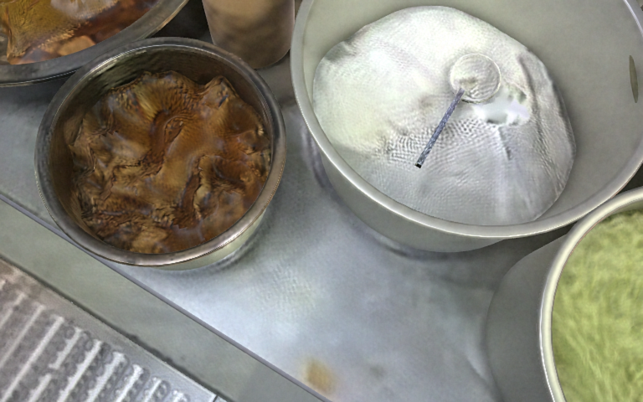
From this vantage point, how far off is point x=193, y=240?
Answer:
12.5 inches.
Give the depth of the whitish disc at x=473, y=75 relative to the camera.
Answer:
It's 14.5 inches away.
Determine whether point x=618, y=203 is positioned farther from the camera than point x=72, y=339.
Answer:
No.
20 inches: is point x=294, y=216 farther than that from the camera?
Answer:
No.
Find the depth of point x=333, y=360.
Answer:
Roughly 13.5 inches from the viewpoint.
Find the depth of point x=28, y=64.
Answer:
Looks like 13.5 inches.
